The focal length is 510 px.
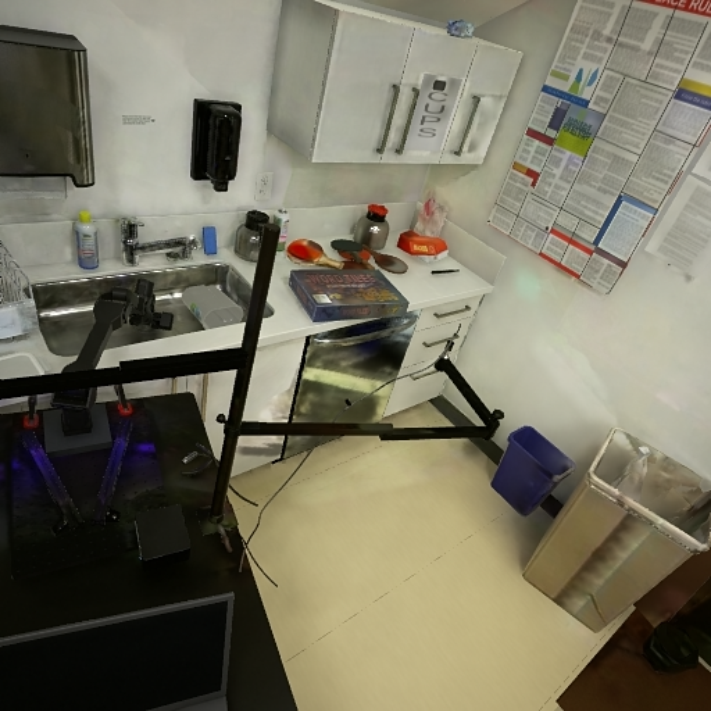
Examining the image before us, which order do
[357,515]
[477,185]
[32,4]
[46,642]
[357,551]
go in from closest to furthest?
[46,642] < [32,4] < [357,551] < [357,515] < [477,185]

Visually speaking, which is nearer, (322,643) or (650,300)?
(322,643)

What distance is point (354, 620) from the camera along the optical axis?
1.89 meters

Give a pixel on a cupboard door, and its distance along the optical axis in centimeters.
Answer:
(433, 59), 185.0 centimeters

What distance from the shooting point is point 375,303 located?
194.0 centimetres

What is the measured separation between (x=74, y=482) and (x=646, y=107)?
215.1 centimetres

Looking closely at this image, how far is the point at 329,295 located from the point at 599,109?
1246 millimetres

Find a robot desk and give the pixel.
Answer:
(60,543)

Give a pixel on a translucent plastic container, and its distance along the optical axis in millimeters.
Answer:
(196,297), 1931 millimeters

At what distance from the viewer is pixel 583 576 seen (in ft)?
6.59

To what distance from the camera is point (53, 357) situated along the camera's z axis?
1.42m

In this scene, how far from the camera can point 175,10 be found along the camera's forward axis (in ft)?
5.13

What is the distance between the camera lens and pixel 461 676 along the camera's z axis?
1.82m

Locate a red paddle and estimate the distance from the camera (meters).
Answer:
[303, 247], 2.237 meters

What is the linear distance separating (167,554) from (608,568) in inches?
64.94

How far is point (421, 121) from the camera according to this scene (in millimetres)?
1986

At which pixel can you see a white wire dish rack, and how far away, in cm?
[21, 324], 139.2 cm

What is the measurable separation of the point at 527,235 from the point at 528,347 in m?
0.52

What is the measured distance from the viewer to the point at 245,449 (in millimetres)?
2091

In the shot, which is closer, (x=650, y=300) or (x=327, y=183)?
(x=650, y=300)

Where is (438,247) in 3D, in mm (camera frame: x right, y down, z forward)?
(396, -516, 2452)

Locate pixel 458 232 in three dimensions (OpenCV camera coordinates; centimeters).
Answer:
(52.0, -61.7, 257.1)
